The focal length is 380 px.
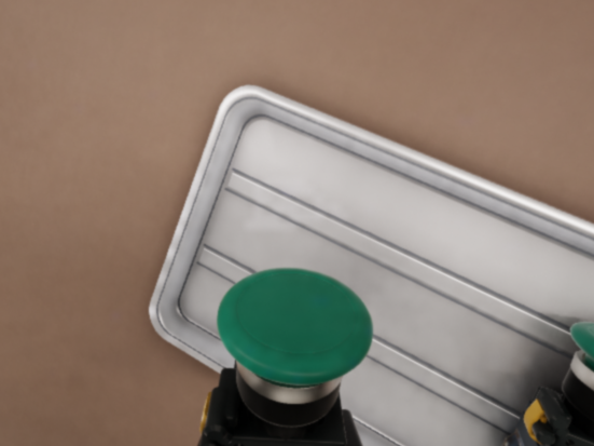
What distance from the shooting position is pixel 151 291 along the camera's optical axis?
222mm

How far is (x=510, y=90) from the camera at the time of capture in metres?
0.163

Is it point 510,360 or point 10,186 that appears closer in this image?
point 510,360

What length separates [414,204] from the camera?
0.177 metres

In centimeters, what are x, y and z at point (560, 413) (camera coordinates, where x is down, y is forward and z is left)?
(6.9, 14.4, -9.5)

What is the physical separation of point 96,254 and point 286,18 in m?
0.172

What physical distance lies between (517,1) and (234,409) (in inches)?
7.22

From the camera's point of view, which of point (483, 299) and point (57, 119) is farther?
point (57, 119)

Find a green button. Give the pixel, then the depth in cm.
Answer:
(279,426), 10.0 cm

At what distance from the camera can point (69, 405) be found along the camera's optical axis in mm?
251

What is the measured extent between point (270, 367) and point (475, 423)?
0.148 metres

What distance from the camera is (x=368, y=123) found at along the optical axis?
7.05 inches

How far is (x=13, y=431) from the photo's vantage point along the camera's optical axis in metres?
0.269

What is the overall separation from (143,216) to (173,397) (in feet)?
0.362

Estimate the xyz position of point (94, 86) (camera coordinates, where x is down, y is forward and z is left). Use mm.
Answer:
(-78, 214, 116)

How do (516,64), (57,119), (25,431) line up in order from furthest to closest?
(25,431) → (57,119) → (516,64)

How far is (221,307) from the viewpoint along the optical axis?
0.097 m

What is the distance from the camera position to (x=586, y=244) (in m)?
0.157
